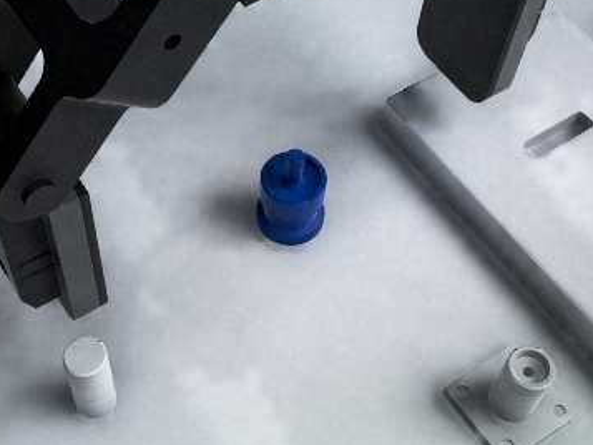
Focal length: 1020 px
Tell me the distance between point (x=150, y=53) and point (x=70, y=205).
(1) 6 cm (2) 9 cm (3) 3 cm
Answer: 3
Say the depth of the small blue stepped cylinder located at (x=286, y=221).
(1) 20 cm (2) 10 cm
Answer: 1
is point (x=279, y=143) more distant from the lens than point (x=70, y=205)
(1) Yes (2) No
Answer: 1
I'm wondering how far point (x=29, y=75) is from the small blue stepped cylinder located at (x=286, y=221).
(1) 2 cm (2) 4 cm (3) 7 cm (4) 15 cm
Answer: 3
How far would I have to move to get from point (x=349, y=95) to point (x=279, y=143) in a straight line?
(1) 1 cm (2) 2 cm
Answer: 2
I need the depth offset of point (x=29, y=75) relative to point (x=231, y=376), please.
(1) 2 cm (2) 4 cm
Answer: 2
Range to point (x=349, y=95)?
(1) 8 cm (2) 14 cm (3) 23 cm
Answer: 3
